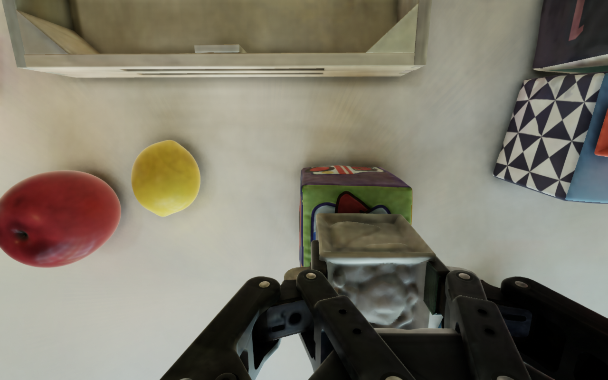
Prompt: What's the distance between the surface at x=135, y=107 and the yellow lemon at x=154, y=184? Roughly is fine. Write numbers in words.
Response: Nine centimetres.

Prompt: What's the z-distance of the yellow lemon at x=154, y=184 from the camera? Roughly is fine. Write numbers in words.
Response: Twenty-two centimetres.

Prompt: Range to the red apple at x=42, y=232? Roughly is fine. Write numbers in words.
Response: Twenty-one centimetres.

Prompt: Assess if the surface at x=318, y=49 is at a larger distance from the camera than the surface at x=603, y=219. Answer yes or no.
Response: No.

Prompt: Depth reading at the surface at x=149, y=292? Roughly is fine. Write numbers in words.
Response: Thirty-one centimetres.

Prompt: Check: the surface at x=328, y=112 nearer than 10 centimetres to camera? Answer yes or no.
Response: No.

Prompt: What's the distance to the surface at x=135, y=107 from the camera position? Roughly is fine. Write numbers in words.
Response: Twenty-six centimetres.

